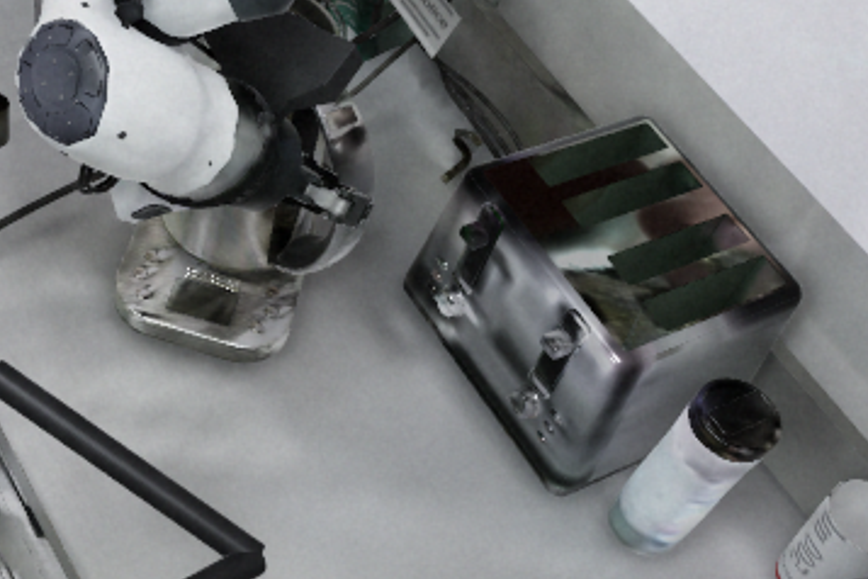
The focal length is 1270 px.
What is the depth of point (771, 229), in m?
1.12
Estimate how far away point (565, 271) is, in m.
1.04
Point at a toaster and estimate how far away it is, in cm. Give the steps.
Location: (577, 363)
Endpoints: (469, 380), (719, 192)
Size in pixels = √((719 - 469)² + (380 - 192)²) = 313 px
True size ≈ 27.1 cm
Depth = focal length × true size / size in pixels = 1270 × 27.1 / 313 = 110.0 cm
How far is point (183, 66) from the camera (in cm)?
78.2
